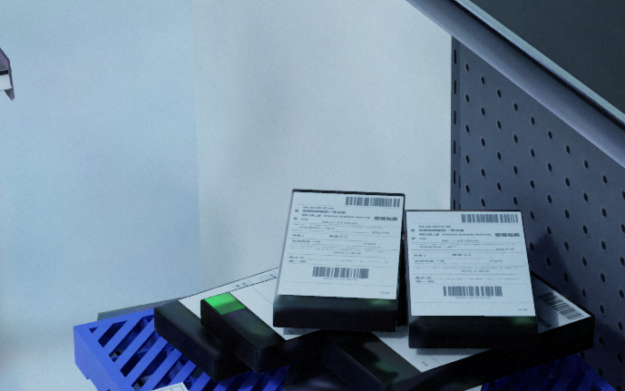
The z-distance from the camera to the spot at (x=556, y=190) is 5.7ft.
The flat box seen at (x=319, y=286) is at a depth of 5.3ft.
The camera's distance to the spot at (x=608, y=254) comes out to 5.5ft.
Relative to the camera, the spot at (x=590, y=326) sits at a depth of 5.4ft.
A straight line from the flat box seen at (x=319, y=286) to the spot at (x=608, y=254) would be 0.7ft long.
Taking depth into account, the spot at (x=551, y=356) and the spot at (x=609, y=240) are 0.3ft apart.
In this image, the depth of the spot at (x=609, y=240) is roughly 5.5ft.
